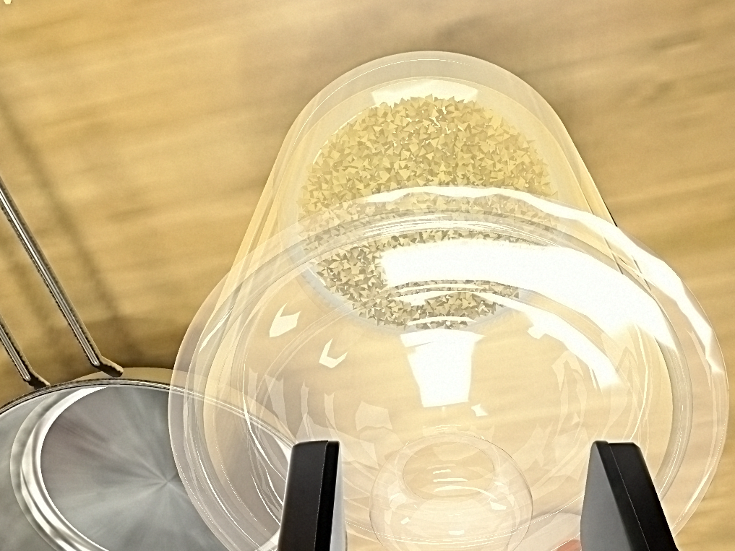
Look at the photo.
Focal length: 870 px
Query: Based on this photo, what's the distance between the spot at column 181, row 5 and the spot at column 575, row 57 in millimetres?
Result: around 96 millimeters
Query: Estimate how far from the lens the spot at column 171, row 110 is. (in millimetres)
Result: around 222 millimeters
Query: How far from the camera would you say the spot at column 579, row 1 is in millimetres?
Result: around 204 millimeters
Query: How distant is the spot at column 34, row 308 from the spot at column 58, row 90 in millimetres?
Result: around 68 millimeters
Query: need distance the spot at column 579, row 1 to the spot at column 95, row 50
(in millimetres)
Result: around 117 millimeters
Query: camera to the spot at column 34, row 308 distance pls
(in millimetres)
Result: around 254 millimeters
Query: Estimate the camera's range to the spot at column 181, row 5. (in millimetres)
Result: around 209 millimeters
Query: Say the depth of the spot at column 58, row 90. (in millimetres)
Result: around 221 millimeters
